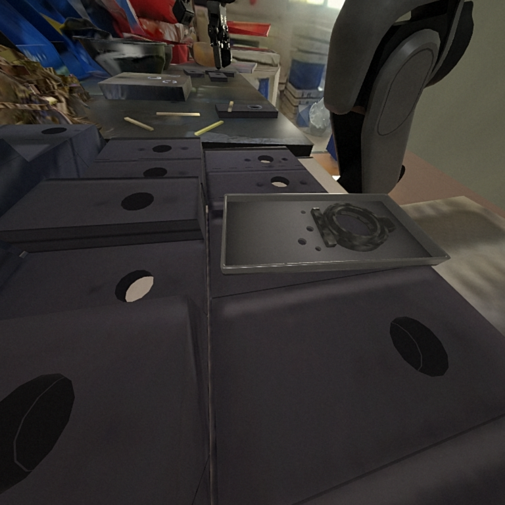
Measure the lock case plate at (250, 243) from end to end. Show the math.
Actual size ≈ 11.1 cm
Opposite edges: (222, 234), (428, 234)
Size in pixels = 428 - 222 = 206 px
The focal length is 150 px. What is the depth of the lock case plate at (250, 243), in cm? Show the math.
Distance = focal length · actual size / size in pixels = 150 · 11.1 / 206 = 8.1 cm
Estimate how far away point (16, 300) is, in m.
0.074
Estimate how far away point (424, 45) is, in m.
0.315
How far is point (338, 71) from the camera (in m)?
0.392
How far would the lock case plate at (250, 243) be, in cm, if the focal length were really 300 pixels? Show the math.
Distance = focal length · actual size / size in pixels = 300 · 11.1 / 206 = 16.2 cm
